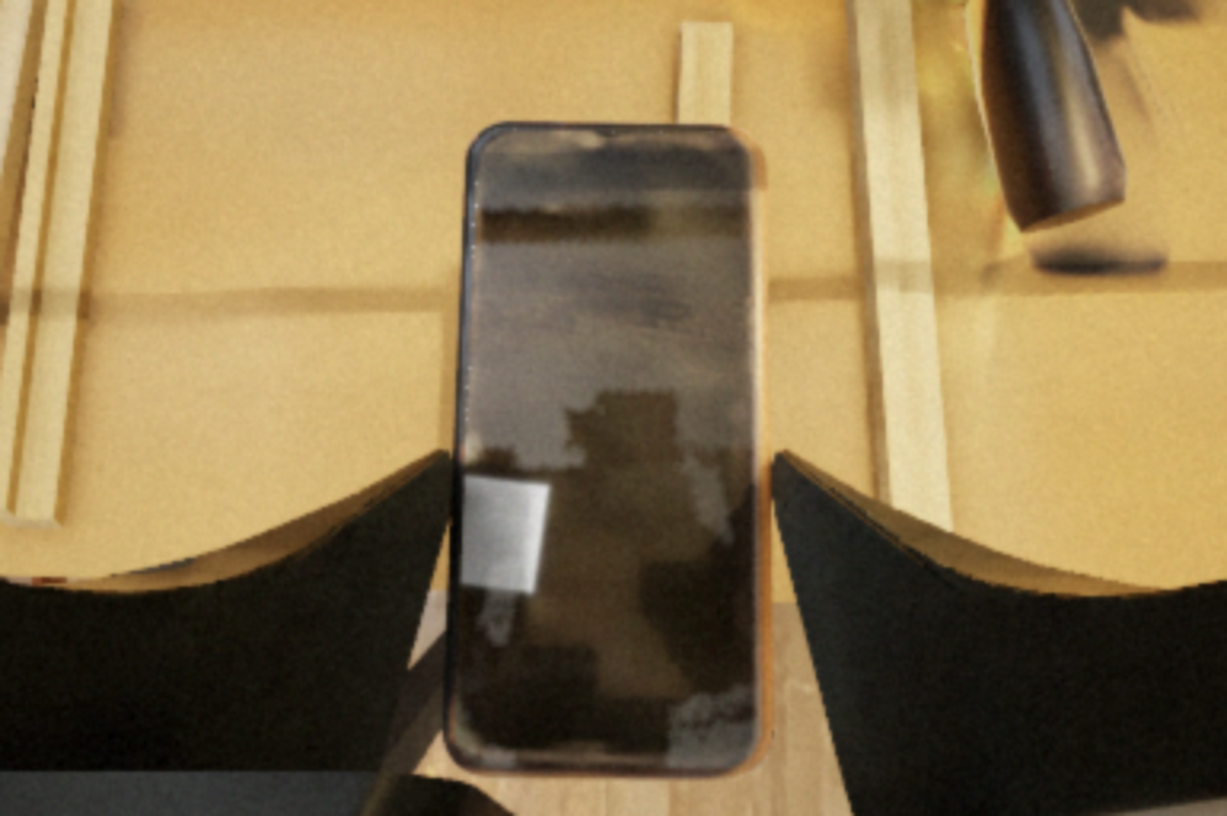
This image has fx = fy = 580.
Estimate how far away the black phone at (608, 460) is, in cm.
14.7
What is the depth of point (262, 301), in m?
0.24
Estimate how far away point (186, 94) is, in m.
0.24
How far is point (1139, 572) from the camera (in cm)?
22.4
